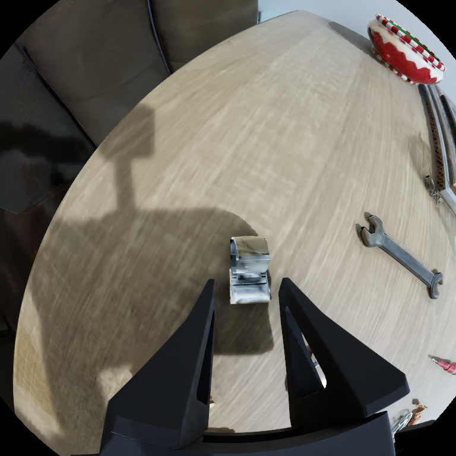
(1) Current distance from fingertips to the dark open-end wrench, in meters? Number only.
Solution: 0.136
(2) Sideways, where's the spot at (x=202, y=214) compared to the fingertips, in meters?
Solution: left by 0.027
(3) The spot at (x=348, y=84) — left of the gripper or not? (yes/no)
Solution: no
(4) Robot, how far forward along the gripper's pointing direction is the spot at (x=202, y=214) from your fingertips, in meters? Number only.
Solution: 0.040
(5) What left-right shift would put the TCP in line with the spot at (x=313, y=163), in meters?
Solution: right by 0.052
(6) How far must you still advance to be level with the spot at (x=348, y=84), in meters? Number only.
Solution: 0.160
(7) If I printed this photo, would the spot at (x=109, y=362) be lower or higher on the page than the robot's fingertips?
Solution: lower
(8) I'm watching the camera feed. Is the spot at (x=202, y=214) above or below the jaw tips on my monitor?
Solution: above
